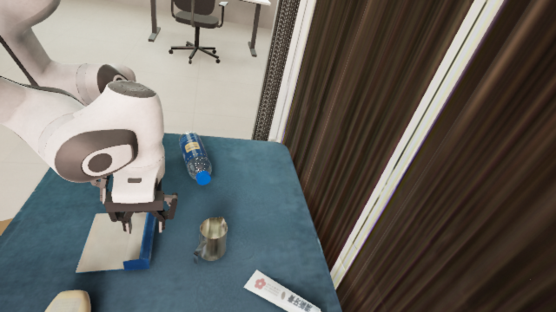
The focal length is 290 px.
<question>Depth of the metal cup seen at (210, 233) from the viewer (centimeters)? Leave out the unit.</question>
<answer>69.8</answer>
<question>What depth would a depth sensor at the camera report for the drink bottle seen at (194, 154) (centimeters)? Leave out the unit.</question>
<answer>85.2</answer>
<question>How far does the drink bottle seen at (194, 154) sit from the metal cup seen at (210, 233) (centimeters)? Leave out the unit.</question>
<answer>26.0</answer>
